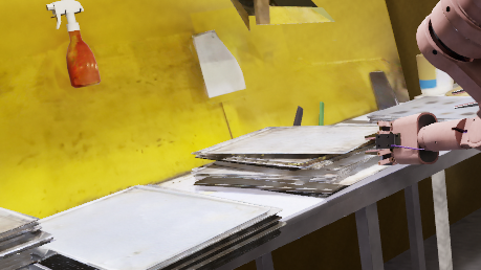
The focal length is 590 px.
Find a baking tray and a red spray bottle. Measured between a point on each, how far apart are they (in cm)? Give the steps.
Baking tray: pixel (344, 134), depth ≈ 152.6 cm
Red spray bottle: pixel (87, 63), depth ≈ 146.8 cm
Offset in the image plane ≈ 66.8 cm
Depth offset = 152.6 - 146.8 = 5.8 cm
Distance = sqrt(offset in the image plane^2 + depth offset^2) = sqrt(66.8^2 + 5.8^2) = 67.1 cm
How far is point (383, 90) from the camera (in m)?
2.200
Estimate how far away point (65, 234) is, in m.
1.129
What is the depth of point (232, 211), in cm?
113.2
